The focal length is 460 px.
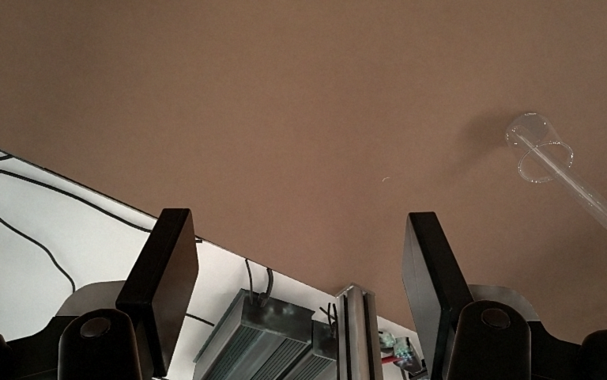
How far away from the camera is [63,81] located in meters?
0.472

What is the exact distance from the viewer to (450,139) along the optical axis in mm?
503

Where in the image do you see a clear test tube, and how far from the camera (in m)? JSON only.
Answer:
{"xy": [544, 156], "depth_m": 0.452}

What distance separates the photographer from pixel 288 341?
67.6 cm

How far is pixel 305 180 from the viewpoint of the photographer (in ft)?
1.795

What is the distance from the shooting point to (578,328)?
72.9 centimetres

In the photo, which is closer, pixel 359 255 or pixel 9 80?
pixel 9 80

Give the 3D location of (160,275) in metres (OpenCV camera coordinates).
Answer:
(-0.030, 0.018, 0.096)

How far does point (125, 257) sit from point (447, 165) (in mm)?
452

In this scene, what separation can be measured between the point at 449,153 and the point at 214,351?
0.478 meters

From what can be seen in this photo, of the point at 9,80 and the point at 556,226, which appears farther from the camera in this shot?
the point at 556,226

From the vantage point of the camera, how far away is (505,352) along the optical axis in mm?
75

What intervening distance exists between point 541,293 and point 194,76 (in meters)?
0.565

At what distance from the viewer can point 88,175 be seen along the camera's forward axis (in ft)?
1.814

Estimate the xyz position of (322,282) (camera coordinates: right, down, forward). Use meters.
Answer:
(0.028, 0.134, 0.673)

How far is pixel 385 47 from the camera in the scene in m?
0.437

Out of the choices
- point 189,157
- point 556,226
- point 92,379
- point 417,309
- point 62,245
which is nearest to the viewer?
point 92,379

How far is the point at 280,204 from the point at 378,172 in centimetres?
12.7
